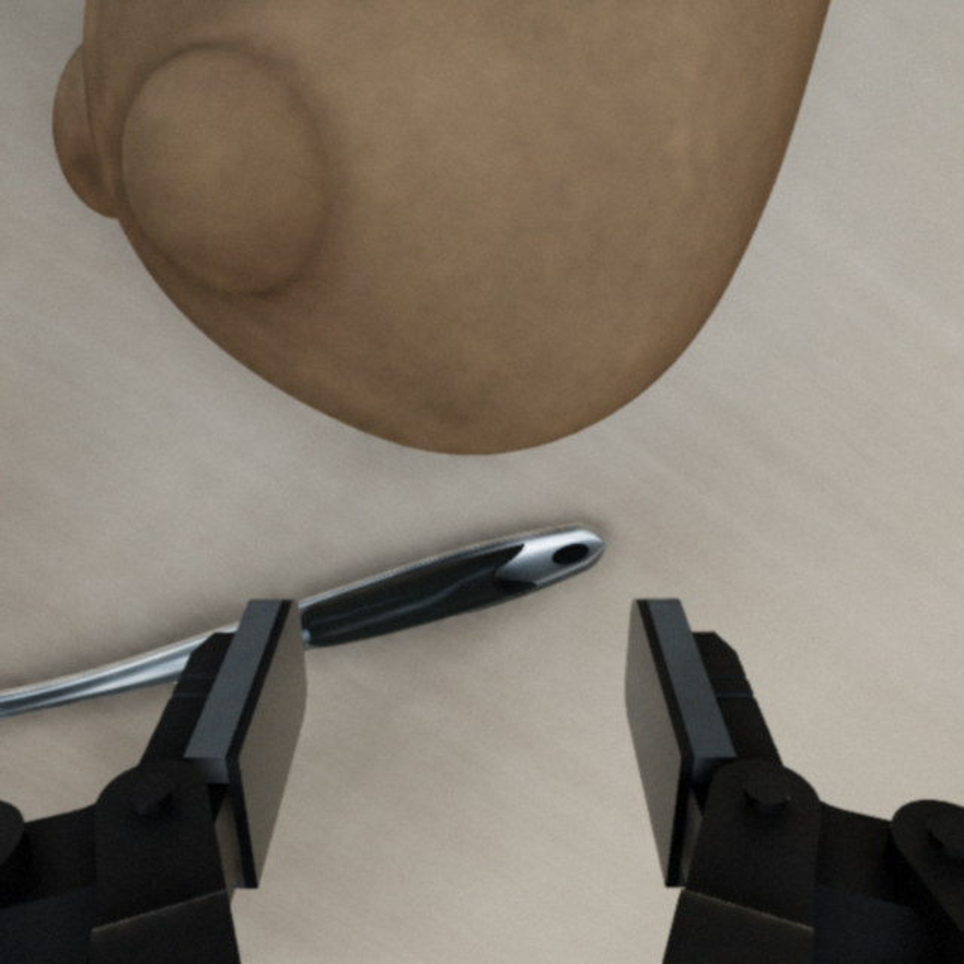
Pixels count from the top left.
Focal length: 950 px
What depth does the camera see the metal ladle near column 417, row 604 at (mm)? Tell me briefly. About 276 mm.
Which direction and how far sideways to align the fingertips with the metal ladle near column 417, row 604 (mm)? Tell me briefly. About 16 mm to the left, I think.
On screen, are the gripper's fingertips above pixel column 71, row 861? Yes.
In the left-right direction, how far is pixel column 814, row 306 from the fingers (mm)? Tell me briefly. 97 mm to the right, roughly.
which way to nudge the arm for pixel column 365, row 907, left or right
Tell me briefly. My answer: left.
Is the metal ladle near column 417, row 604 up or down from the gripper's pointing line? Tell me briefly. Move the gripper down.
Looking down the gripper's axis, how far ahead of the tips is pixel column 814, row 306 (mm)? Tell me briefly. I'd say 145 mm.
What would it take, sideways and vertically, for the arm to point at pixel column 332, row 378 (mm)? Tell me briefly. Jog 25 mm to the left and 30 mm up.
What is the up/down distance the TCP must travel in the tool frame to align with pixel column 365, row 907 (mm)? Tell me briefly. Jog 184 mm down.
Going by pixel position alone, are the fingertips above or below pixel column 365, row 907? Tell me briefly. In the picture, the fingertips are above pixel column 365, row 907.
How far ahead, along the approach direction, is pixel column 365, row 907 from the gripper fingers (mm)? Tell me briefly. About 106 mm.
